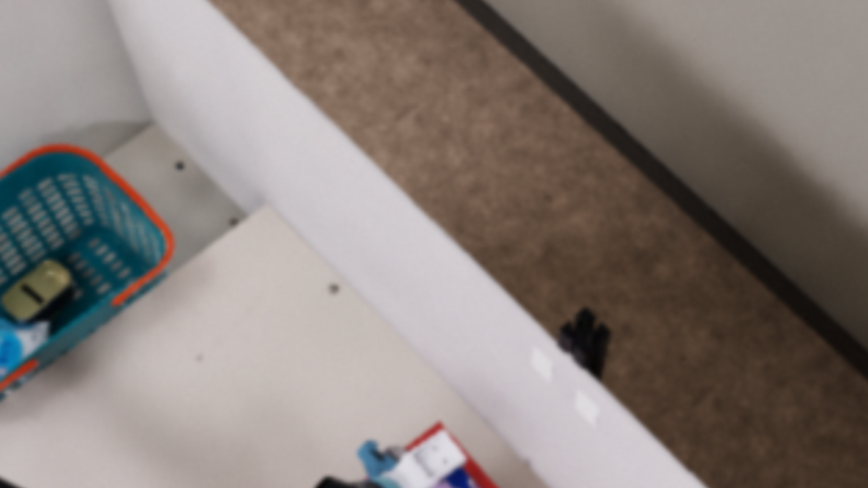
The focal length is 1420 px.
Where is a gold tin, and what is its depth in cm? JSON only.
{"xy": [40, 295], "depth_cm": 209.0}
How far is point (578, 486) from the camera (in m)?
1.83
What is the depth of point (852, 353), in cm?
290.9
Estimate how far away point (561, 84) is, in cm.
309.2
